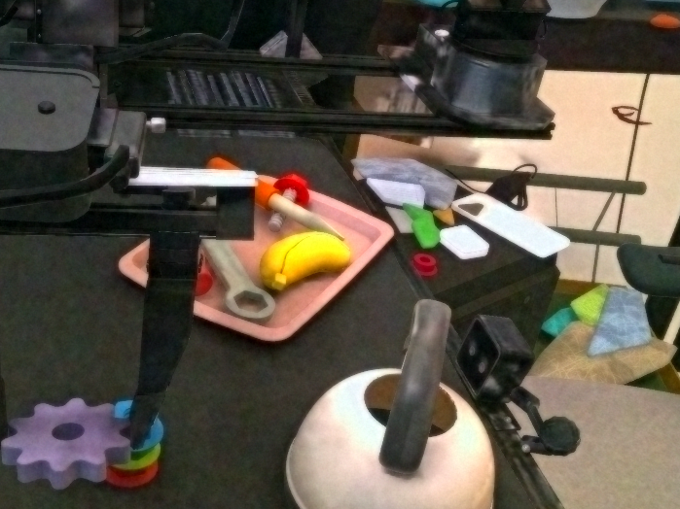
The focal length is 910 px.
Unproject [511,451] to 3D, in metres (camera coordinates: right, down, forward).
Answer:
(0.111, 0.128, 0.603)

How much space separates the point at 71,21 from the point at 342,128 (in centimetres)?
67.7

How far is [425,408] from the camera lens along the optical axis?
1.505 feet

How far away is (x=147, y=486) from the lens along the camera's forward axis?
52.1cm

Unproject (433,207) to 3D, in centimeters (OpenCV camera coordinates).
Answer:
(12.2, -6.2, 120.9)

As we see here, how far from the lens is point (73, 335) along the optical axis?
2.043ft

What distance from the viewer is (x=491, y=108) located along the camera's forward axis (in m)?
1.03

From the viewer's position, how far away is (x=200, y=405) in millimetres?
586

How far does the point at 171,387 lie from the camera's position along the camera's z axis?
596 millimetres

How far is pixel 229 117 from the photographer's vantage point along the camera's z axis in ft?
3.09

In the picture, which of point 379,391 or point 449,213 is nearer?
point 379,391

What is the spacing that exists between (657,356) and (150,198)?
0.91 meters

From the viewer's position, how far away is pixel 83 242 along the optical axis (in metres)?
0.72

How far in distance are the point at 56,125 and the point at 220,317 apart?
0.40 m

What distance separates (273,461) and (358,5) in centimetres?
75.7

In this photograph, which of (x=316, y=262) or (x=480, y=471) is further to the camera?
(x=316, y=262)

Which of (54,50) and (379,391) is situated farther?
(379,391)
